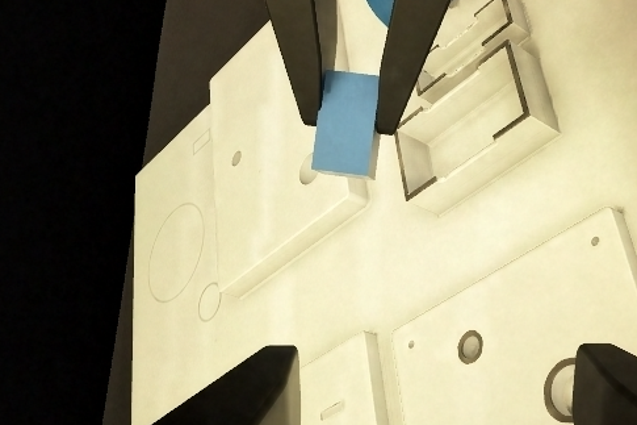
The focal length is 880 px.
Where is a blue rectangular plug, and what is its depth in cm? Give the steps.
Position in the image: (353, 121)
Edge pixels: (342, 176), (355, 72)
Size in the image = sqrt((355 - 342)^2 + (176 - 72)^2) = 105 px
Real size: about 2.1 cm
Depth = focal length * real size / size in the image = 880 * 2.1 / 105 = 17.6 cm
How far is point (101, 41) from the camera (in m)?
1.041
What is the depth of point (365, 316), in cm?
39.4
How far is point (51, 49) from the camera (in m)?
0.993
